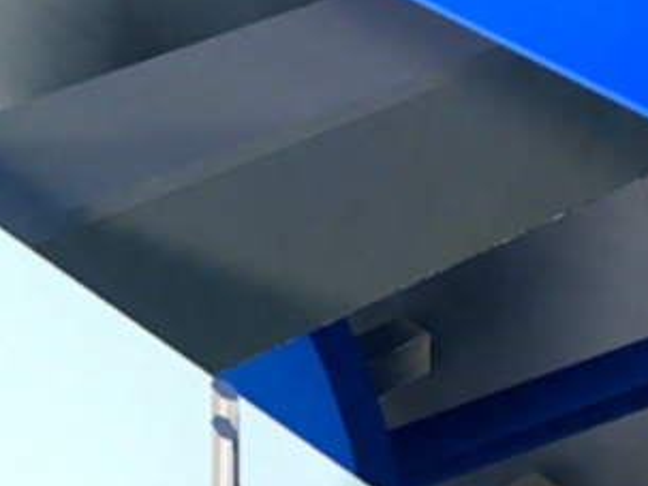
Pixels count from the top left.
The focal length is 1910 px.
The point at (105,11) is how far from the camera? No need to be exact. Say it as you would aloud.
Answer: One hundred seventy-one centimetres
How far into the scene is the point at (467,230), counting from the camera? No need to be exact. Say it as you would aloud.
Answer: Thirty-one centimetres
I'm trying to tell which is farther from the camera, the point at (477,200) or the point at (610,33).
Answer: The point at (477,200)
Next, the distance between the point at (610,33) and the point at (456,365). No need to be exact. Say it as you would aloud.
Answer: One hundred thirty-six centimetres
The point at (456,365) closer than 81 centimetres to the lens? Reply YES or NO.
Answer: NO
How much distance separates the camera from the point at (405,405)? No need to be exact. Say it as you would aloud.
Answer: One hundred fifty-six centimetres
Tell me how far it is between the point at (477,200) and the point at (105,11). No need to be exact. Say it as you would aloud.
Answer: One hundred forty-three centimetres
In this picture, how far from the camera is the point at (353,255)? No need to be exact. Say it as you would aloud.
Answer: Thirty centimetres
